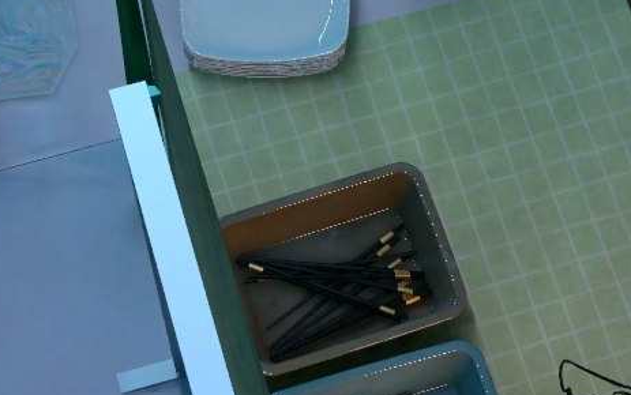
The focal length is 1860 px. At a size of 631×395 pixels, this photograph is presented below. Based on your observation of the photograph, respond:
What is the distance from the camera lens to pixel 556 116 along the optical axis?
2.639 m

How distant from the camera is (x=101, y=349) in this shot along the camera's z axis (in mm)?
2516

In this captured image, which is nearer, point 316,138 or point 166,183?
point 166,183

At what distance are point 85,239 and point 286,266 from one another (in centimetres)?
28.4

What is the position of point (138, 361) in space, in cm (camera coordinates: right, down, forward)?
(-24.0, 22.2, 251.1)

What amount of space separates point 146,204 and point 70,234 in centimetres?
90.5

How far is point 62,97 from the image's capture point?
2.638 metres

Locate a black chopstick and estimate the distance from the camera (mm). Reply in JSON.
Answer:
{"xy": [386, 309], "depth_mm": 2513}

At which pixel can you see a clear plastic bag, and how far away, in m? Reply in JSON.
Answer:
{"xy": [3, 36], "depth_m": 2.659}

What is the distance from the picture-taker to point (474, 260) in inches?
100.98

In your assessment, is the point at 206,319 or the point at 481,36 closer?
the point at 206,319

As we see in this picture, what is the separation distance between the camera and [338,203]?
2528mm

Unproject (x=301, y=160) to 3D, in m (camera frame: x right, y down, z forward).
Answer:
(-0.019, -0.053, 2.611)

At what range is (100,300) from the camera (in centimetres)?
253.9

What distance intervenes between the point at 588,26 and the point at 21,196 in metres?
0.847

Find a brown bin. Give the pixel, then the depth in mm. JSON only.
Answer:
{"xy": [340, 215], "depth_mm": 2556}

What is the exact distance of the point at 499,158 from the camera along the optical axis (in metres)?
2.616

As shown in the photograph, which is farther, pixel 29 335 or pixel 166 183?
pixel 29 335

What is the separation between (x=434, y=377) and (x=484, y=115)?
0.402 m

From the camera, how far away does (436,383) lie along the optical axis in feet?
8.174
